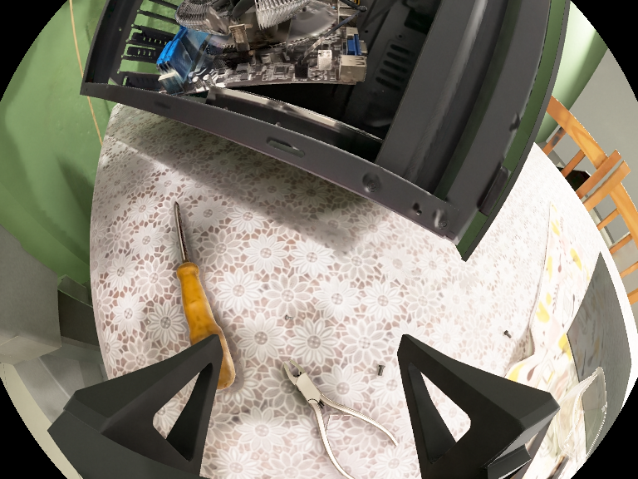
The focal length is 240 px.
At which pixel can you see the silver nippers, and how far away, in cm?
(314, 398), 13.7 cm

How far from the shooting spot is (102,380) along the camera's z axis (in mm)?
418

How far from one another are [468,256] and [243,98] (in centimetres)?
15.8

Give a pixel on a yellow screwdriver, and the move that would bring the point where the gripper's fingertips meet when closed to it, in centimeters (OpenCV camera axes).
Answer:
[189,284], offset (-8.7, -2.0, 4.5)

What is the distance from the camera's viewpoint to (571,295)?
0.22m

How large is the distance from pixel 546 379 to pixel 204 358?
1.126 feet

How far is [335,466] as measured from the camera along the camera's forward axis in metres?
0.11

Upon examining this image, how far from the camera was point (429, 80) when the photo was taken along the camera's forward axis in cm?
8.2

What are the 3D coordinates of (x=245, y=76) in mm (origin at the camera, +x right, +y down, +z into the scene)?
(-59, -131, 154)

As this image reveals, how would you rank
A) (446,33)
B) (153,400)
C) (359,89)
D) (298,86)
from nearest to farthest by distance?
(153,400) → (446,33) → (359,89) → (298,86)

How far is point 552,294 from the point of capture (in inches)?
8.46

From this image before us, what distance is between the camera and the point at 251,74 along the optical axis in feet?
0.51

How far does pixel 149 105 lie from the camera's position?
11.5 centimetres

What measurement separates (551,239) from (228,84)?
1.632ft

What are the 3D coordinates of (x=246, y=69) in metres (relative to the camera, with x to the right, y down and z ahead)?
(-0.058, -0.135, 0.151)

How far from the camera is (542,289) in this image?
0.708 feet

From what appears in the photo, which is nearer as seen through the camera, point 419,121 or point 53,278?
point 419,121

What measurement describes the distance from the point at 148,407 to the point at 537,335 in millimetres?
343

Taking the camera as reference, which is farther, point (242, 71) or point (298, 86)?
point (298, 86)
